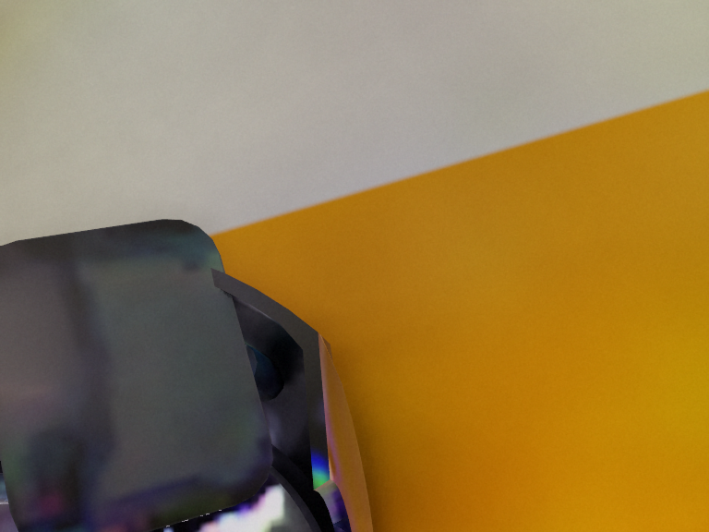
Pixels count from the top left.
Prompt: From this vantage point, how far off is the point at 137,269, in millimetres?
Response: 101 millimetres

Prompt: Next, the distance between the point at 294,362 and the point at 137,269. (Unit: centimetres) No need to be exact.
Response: 3 centimetres

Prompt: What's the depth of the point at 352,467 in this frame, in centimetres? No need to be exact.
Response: 11 centimetres

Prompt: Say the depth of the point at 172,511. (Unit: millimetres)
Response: 92 millimetres

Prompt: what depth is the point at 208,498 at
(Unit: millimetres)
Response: 94 millimetres

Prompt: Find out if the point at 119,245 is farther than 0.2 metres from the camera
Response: nope

